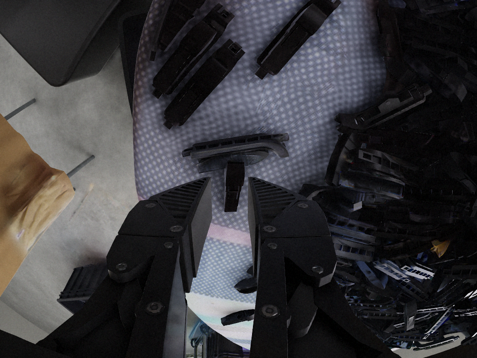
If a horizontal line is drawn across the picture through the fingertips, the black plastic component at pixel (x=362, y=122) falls above it.
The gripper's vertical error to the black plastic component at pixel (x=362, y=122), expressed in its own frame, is 4.9 centimeters up.
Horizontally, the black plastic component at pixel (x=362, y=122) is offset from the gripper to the right.
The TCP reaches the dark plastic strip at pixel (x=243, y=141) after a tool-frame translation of 0.9 centimeters right, 3.2 centimeters up and 3.3 centimeters forward.
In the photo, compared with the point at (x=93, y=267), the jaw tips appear higher.
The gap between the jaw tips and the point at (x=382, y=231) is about 13.5 centimeters.
